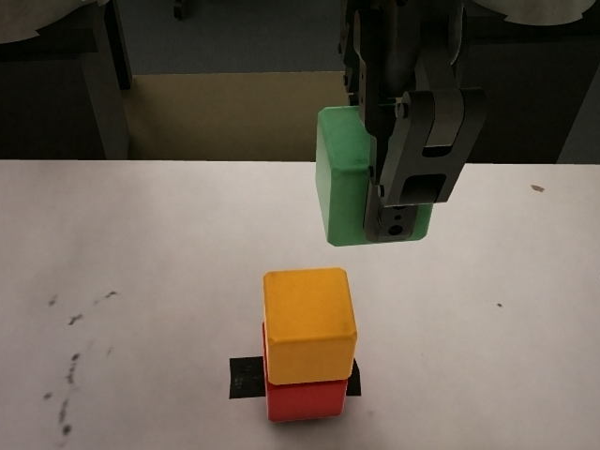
<question>Where along the depth axis is the red block at (x=292, y=402), counting from the camera?
A: 178.4 centimetres
B: 39.1 centimetres
C: 18.3 centimetres
D: 83.6 centimetres</question>
<answer>B</answer>
<question>If I'm looking through this camera, how far away is the yellow block at (x=302, y=337)?
A: 20.7 centimetres
B: 56.4 centimetres
C: 34.1 centimetres
D: 93.0 centimetres</question>
<answer>C</answer>
<question>Report the depth value at the point at (x=285, y=96).
A: 134.5 centimetres
B: 58.9 centimetres
C: 203.3 centimetres
D: 89.0 centimetres</question>
<answer>D</answer>
<question>From where the camera stands, is the point at (x=542, y=187) or the point at (x=427, y=103) closer?
A: the point at (x=427, y=103)
B: the point at (x=542, y=187)</question>
<answer>A</answer>
<question>Relative to the point at (x=92, y=190), how far back does the point at (x=274, y=24) sit?
A: 155.6 centimetres
B: 105.9 centimetres</question>
<answer>A</answer>
<question>How far away does the point at (x=203, y=172) sit from the point where this was shot?
A: 55.5 centimetres
B: 175.6 centimetres
C: 98.8 centimetres
D: 312.2 centimetres</question>
<answer>A</answer>
<question>How far back from the lens is the point at (x=371, y=277)?
A: 25.8 centimetres
B: 48.7 centimetres
C: 13.6 centimetres</question>
<answer>B</answer>
